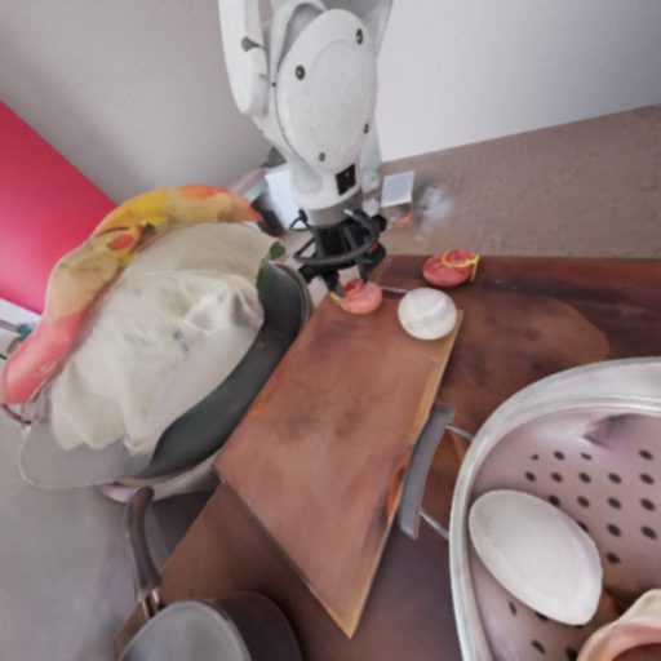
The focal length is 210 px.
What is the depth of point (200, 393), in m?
0.322
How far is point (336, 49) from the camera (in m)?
0.128
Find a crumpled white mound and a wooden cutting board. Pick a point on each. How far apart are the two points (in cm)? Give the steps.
Crumpled white mound: at (169, 320), depth ~ 30.9 cm
Wooden cutting board: at (309, 443), depth ~ 30.7 cm
Gap in the image plane ~ 26.9 cm
Depth gap = 30.9 - 30.7 = 0.2 cm
Distance = sqrt(gap in the image plane**2 + depth gap**2) = sqrt(26.9**2 + 0.2**2) = 26.9 cm
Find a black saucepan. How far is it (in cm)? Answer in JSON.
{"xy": [275, 640], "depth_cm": 19.7}
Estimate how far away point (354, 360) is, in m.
0.357
